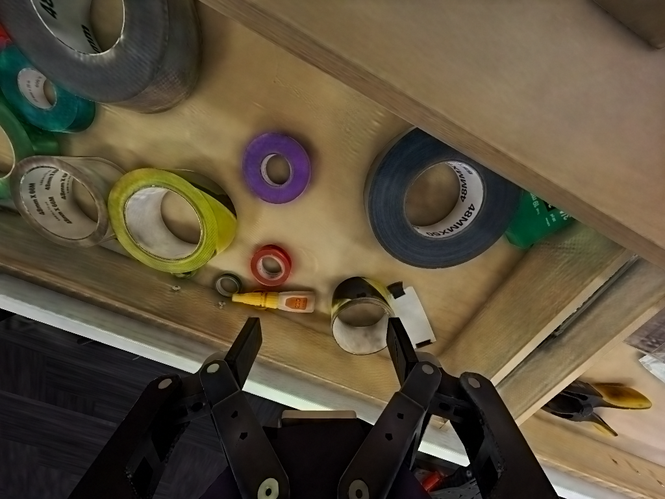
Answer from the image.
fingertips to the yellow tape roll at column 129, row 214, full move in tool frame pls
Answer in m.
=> left by 0.211 metres / up by 0.054 metres / forward by 0.100 metres
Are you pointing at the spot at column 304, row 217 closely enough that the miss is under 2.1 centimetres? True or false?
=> false
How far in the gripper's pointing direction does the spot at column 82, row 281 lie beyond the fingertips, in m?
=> about 0.079 metres
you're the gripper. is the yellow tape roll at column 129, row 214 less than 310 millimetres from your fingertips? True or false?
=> true
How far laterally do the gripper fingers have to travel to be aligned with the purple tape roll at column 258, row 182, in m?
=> left by 0.077 metres
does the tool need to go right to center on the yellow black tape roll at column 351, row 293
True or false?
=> true
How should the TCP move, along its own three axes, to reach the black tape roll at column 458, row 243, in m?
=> right by 0.141 metres / up by 0.024 metres / forward by 0.093 metres
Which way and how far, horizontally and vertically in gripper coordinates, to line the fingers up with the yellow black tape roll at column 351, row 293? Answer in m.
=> right by 0.028 metres / down by 0.045 metres
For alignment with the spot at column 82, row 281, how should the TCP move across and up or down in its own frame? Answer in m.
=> left by 0.265 metres / down by 0.014 metres
